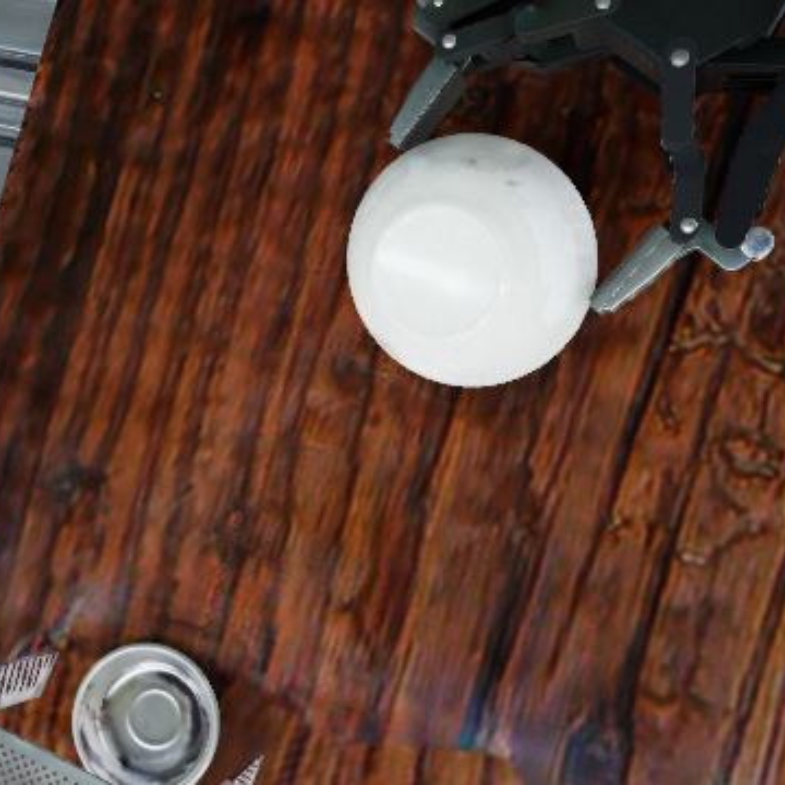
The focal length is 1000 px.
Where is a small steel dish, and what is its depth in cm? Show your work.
Location: (121, 707)
Edge pixels: (71, 714), (218, 714)
Size in pixels = 218 − 71 = 147 px
Actual size ≈ 6.4 cm
Depth = focal length × actual size / size in pixels = 1000 × 6.4 / 147 = 43.5 cm
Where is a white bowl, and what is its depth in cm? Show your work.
Location: (461, 304)
Edge pixels: (472, 133), (472, 385)
Size in pixels = 385 − 133 = 252 px
Actual size ≈ 9.5 cm
Depth = focal length × actual size / size in pixels = 1000 × 9.5 / 252 = 37.7 cm
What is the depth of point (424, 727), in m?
0.413
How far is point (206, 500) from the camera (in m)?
0.446
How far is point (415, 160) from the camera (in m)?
0.378
